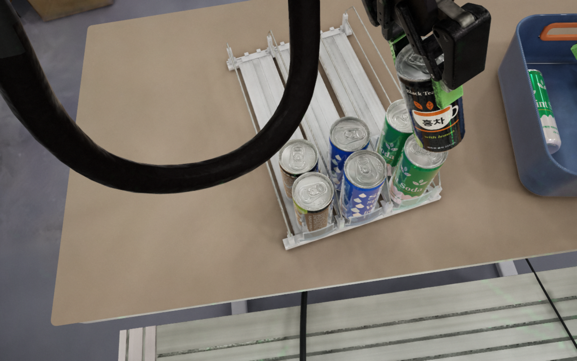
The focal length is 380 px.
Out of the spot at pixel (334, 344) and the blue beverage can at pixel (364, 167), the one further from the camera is the spot at pixel (334, 344).
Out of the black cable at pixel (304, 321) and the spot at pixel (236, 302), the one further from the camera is the spot at pixel (236, 302).
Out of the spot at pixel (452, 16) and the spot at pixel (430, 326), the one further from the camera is the spot at pixel (430, 326).
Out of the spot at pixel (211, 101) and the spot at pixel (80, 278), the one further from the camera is the spot at pixel (211, 101).
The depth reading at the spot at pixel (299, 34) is 25.6 centimetres.
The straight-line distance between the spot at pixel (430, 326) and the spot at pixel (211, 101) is 55.2 centimetres.
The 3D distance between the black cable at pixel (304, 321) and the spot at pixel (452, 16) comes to 51.0 centimetres.
